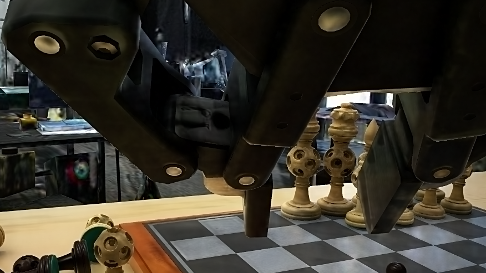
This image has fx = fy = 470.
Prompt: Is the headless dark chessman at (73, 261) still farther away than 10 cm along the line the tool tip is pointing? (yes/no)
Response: yes

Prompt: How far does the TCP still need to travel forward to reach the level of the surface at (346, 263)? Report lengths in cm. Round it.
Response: approximately 19 cm

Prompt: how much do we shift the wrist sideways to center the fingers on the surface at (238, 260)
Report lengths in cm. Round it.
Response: left by 2 cm

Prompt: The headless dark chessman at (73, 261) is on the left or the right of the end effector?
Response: left

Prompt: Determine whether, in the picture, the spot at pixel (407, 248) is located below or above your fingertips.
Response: below

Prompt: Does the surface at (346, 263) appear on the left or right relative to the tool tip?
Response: right

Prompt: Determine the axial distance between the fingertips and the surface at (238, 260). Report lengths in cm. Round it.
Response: approximately 19 cm

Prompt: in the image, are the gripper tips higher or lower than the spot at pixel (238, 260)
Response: higher

